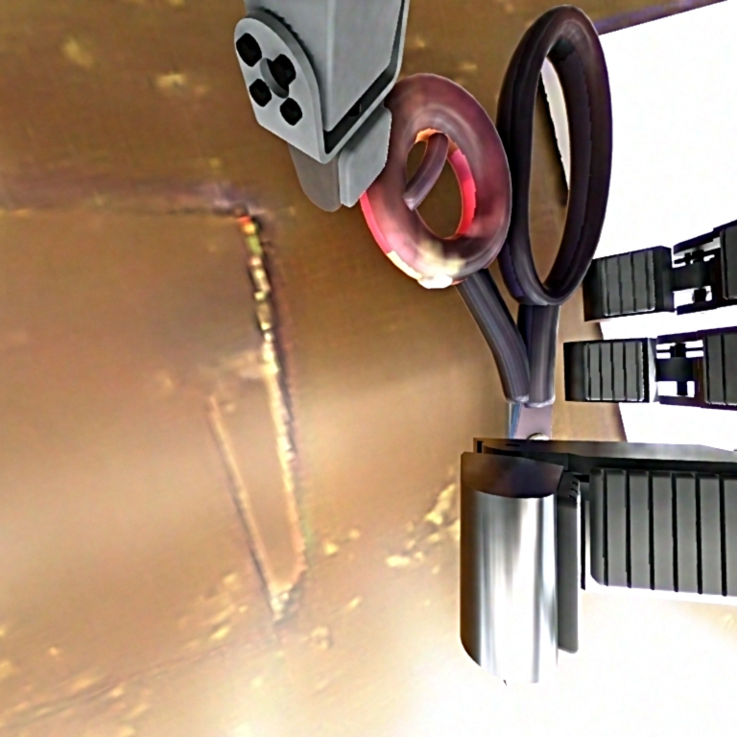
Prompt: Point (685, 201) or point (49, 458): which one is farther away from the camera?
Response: Point (685, 201).

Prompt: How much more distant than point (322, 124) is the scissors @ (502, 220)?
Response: Approx. 43 millimetres.

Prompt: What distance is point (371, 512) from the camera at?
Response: Approx. 157 millimetres.

